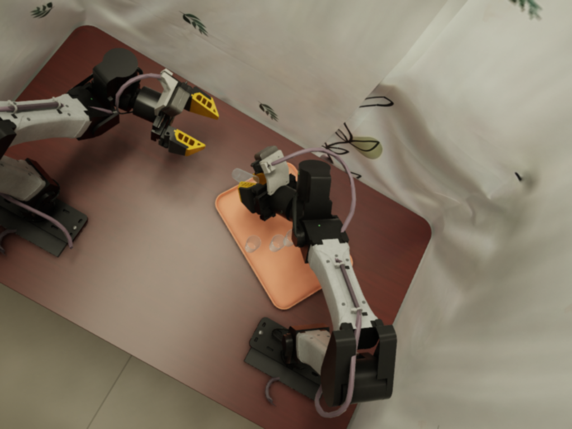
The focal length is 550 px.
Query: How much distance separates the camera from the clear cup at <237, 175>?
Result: Close to 1.120 meters.
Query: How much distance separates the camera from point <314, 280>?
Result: Close to 1.236 meters.
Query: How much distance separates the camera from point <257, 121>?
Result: Close to 1.316 meters.
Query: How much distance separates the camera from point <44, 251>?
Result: Close to 1.135 meters.
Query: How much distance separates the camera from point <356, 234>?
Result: Close to 1.290 meters.
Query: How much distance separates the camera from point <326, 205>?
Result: Close to 0.960 meters.
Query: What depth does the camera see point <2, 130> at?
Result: Somewhere near 0.756 meters.
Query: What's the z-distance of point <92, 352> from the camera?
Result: 1.786 meters or so.
